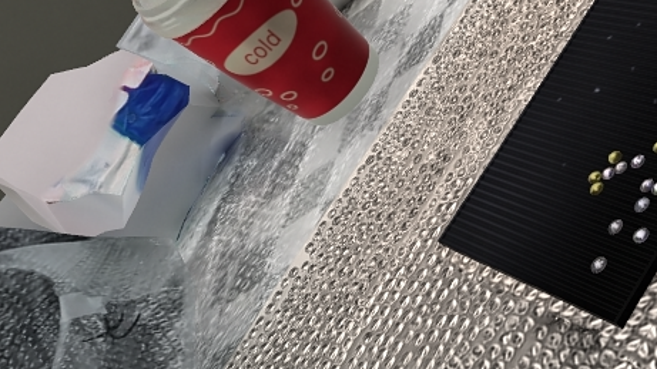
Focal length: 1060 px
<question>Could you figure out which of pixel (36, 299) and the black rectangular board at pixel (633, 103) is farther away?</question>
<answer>pixel (36, 299)</answer>
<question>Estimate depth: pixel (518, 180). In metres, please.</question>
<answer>about 0.450 m</answer>
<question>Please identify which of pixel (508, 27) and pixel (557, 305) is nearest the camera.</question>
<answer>pixel (557, 305)</answer>
